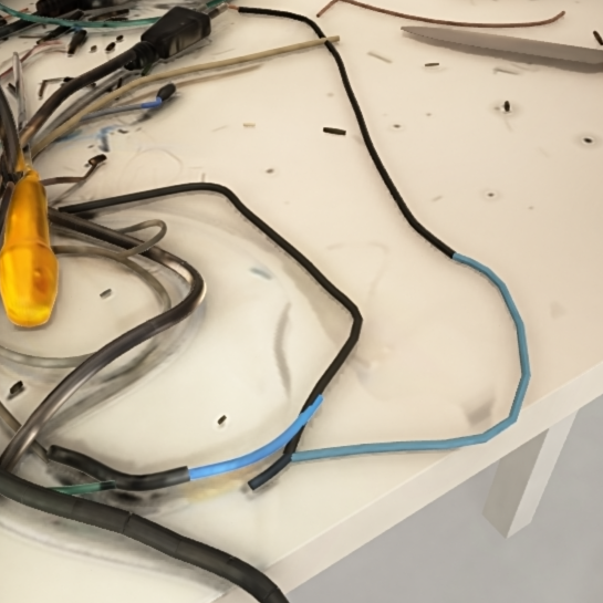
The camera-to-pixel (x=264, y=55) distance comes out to 418 millimetres.
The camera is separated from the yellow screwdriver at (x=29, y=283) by 292 millimetres.
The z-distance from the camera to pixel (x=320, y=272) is 310 millimetres.
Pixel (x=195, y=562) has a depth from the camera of 229 millimetres.
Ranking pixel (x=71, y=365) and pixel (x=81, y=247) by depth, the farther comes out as pixel (x=81, y=247).
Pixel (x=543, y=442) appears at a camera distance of 929 millimetres.
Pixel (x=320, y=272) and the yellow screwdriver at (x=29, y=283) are 104 millimetres apart.
